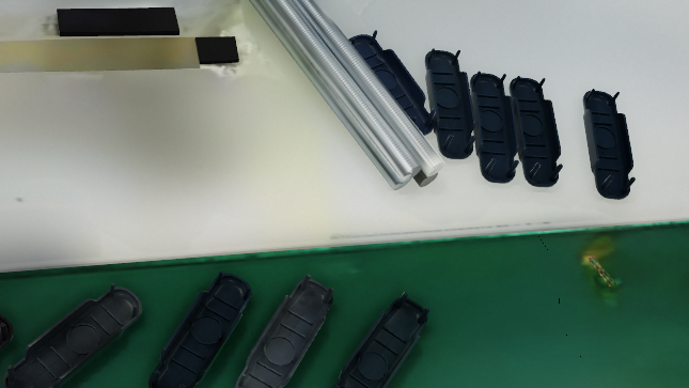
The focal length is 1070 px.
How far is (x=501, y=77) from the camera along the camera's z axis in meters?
0.76

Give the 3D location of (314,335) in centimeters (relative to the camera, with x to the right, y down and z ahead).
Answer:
(-1.8, 8.3, 62.8)

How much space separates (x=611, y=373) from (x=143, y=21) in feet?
1.27

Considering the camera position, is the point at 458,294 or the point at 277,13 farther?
the point at 277,13

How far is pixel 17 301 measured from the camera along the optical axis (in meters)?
0.62

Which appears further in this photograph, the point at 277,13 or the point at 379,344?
the point at 277,13

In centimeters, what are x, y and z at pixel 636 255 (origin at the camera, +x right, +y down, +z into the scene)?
(19.9, 4.2, 72.6)

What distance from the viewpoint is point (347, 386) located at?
24.80 inches

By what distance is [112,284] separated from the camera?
0.61m

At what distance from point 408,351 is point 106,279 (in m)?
0.18

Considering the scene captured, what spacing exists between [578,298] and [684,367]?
3.17 inches

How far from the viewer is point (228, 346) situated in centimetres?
63.0

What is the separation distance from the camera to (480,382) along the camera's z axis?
2.141 feet

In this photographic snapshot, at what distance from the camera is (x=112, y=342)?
1.998 ft

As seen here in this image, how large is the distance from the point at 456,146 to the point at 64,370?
0.30 m

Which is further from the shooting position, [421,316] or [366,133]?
[366,133]

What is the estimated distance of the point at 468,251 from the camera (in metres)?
0.70
